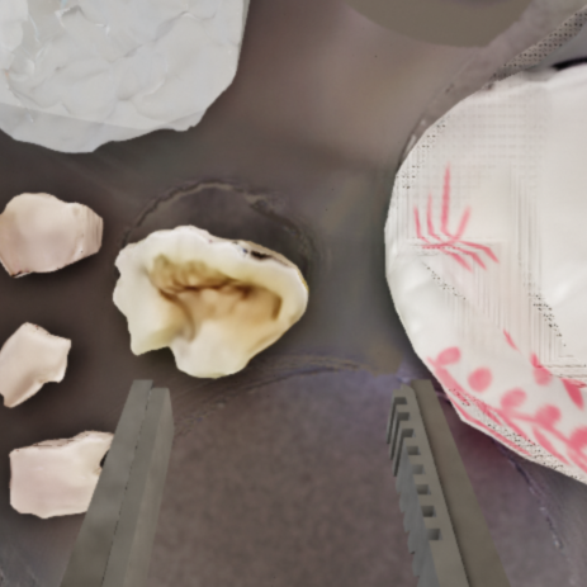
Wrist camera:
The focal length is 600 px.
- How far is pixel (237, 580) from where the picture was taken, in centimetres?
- ~20.5 centimetres
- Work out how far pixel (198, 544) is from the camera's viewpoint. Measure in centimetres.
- ~20.8 centimetres
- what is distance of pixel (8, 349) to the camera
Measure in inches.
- ~8.2 inches
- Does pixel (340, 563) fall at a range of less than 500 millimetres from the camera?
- yes
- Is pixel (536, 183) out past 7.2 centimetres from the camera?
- yes
